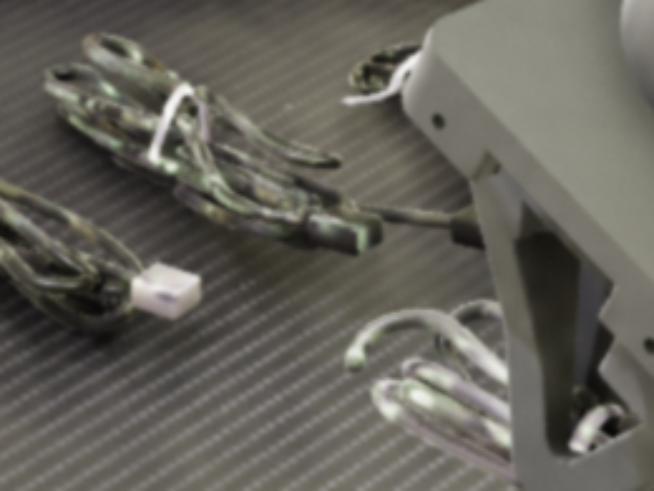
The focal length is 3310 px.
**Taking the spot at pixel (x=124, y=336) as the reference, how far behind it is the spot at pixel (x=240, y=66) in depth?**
11.1 centimeters.

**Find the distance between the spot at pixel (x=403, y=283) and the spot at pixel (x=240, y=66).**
11.2 centimeters.

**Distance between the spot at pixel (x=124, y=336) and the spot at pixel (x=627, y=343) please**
26.0 centimeters.

